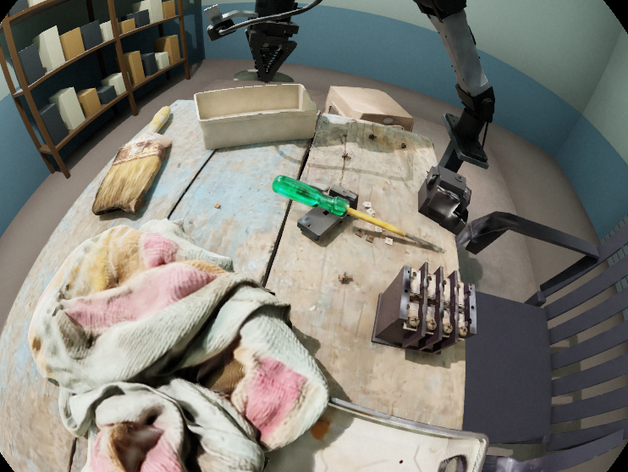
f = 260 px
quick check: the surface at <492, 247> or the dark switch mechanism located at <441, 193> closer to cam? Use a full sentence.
Between the surface at <492, 247> and the dark switch mechanism located at <441, 193>, the one that comes first in depth is the dark switch mechanism located at <441, 193>.
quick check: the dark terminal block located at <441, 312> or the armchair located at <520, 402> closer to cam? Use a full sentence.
Between the dark terminal block located at <441, 312> and the armchair located at <520, 402>, the one that comes first in depth is the dark terminal block.
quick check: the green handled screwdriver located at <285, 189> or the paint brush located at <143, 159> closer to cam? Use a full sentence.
Between the green handled screwdriver located at <285, 189> and the paint brush located at <143, 159>, the one that comes first in depth is the green handled screwdriver.
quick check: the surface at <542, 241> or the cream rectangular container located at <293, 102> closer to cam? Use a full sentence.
Between the surface at <542, 241> and the cream rectangular container located at <293, 102>, the one that comes first in depth is the cream rectangular container located at <293, 102>.
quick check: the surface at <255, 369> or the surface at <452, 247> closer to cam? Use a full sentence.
Between the surface at <255, 369> and the surface at <452, 247>, the one that comes first in depth is the surface at <255, 369>.
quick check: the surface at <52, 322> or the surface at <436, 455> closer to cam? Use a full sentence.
Between the surface at <52, 322> and the surface at <436, 455>, the one that comes first in depth is the surface at <52, 322>.
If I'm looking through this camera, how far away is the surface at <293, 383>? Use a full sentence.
Relative to the camera, the surface at <293, 383> sits at a depth of 0.145m.
